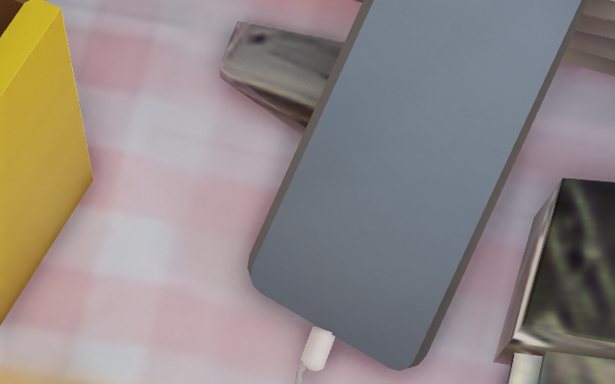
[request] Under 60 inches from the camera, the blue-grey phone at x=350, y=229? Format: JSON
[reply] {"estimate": true}
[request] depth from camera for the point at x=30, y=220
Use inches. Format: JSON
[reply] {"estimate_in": 23.6}
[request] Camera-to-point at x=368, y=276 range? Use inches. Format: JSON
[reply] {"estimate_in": 23.9}
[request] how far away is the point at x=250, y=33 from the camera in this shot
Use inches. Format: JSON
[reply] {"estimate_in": 26.3}
